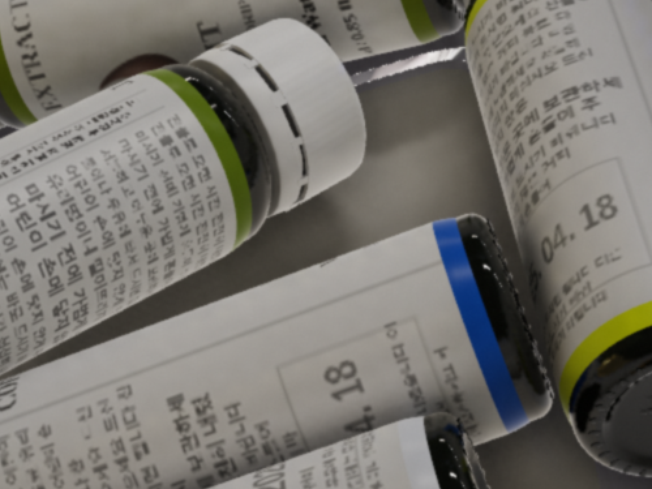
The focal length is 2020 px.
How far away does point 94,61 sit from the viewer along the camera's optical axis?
0.255 metres

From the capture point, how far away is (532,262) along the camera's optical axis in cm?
21.0

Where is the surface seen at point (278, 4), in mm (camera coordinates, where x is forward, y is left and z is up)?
(248, 6, 30)

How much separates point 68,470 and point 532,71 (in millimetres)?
66

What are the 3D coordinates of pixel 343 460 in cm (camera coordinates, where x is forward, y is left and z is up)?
(19.4, -0.2, -2.1)

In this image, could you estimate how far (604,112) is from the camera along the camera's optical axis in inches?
8.32

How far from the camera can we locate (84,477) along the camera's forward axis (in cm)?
20.6

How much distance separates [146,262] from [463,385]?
4.2cm

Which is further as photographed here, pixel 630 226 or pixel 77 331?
pixel 77 331

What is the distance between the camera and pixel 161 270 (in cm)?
22.7

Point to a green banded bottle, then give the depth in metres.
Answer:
(116,193), 0.221 metres

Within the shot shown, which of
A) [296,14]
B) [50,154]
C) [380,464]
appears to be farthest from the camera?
[296,14]

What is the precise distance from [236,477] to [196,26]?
6.8 centimetres

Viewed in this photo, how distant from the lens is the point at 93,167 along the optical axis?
22.1cm

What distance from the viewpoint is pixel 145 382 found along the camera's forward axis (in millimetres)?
207

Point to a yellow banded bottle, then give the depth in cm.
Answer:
(647, 167), 20.5 cm

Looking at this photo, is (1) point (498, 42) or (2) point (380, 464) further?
(1) point (498, 42)

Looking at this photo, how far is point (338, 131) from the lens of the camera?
236mm
